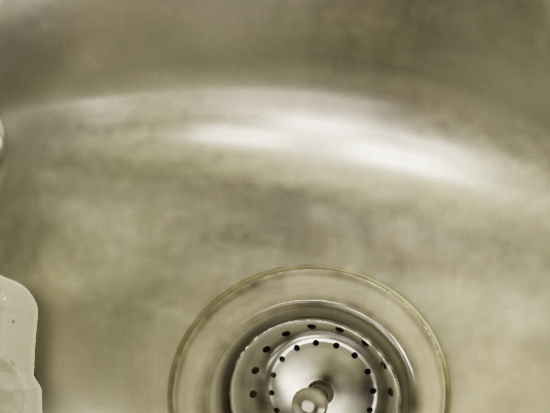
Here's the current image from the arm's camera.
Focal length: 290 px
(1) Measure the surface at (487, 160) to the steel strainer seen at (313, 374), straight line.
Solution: About 13.4 cm, straight-line.
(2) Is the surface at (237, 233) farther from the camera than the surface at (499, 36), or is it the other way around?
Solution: I'd go with the surface at (237, 233).
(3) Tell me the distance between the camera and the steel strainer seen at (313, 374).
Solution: It's 12.5 cm away.
